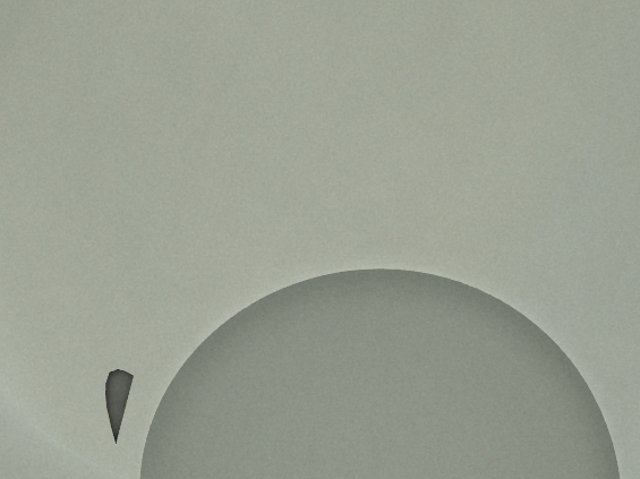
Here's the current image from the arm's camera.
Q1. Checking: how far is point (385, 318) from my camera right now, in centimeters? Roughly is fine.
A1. 20 cm

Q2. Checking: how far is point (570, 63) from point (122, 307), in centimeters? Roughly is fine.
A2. 7 cm

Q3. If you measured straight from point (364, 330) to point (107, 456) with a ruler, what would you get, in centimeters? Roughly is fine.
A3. 9 cm

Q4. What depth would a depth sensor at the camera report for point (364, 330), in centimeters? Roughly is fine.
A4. 20 cm

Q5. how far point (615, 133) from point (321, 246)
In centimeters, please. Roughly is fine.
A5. 6 cm

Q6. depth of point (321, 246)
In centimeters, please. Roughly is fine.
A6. 16 cm

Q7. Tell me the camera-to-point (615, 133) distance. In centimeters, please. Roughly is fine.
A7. 11 cm

